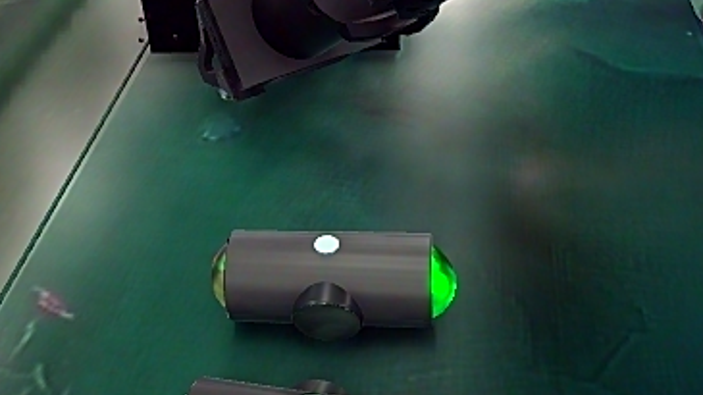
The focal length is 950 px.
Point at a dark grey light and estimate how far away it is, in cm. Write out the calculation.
Location: (355, 270)
Edge pixels: (211, 286), (454, 286)
Apparent span = 454 - 211 = 243 px
Real span ≈ 11.3 cm
Depth = focal length * real span / apparent span = 950 * 11.3 / 243 = 44.2 cm
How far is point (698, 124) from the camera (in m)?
0.562
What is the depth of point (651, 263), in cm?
46.9
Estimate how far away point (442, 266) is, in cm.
43.5
